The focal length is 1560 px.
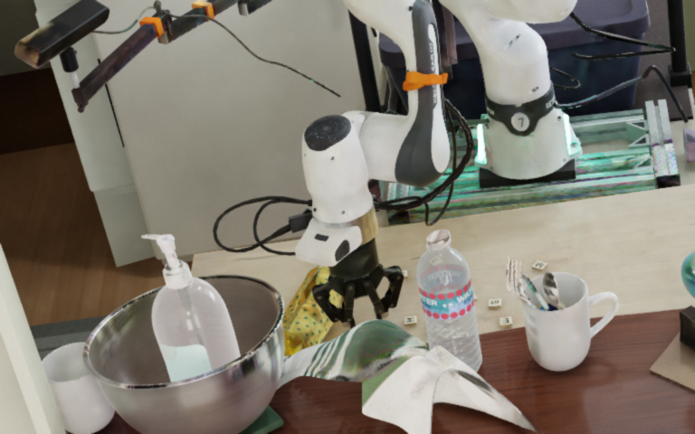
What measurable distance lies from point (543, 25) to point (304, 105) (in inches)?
50.51

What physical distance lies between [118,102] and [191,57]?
231 mm

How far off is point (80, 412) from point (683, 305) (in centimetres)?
89.5

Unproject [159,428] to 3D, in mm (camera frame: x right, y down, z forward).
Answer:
(-225, 254, 1878)

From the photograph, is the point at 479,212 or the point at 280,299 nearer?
the point at 280,299

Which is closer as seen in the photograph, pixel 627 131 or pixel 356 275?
pixel 356 275

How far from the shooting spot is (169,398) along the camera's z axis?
1.841 meters

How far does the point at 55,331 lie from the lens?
164.08 inches

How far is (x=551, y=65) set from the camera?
2843 mm

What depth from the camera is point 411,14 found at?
2.191 meters

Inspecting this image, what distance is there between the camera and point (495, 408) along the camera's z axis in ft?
6.213

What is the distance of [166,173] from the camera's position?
412.2 centimetres

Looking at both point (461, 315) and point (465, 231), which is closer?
point (461, 315)

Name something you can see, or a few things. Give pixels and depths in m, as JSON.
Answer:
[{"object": "water bottle", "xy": [447, 325], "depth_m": 1.931}, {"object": "striped towel", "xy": [385, 353], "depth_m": 1.872}]

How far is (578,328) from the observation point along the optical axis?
1.922m

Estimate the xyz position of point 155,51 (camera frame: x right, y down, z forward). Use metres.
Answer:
(-0.484, -0.418, 3.933)

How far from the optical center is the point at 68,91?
4.060m

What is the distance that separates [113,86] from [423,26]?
75.78 inches
